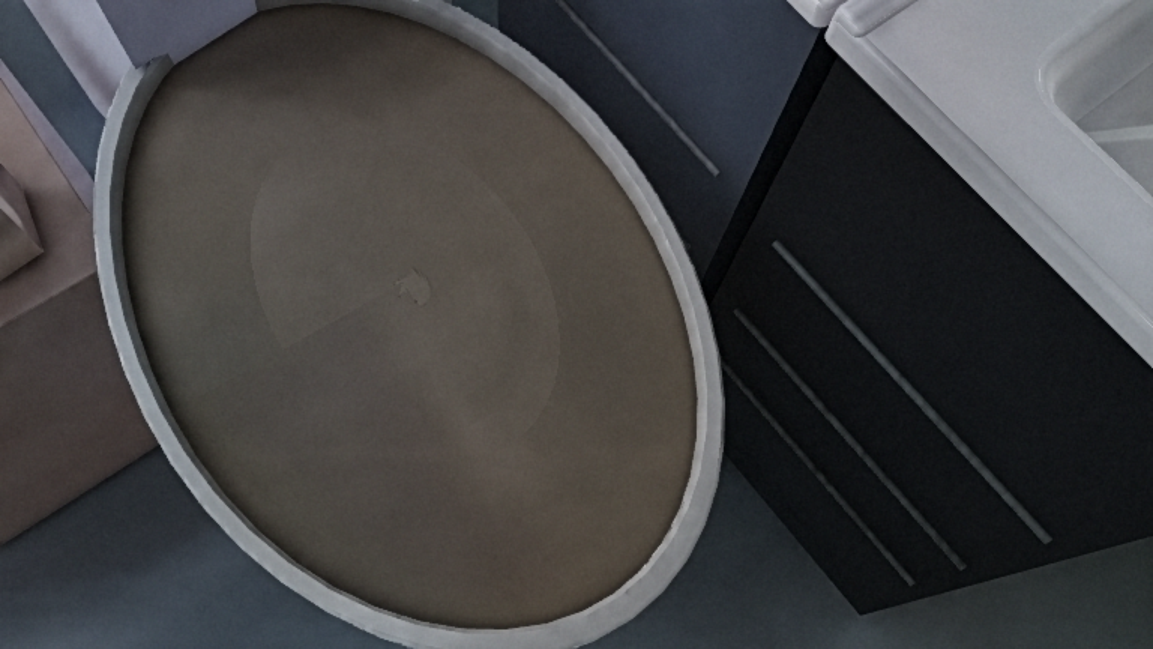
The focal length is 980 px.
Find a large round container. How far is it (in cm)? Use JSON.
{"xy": [392, 389], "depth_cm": 80.2}
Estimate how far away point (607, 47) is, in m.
0.959
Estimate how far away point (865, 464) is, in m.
1.014
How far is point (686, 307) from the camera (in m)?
0.832
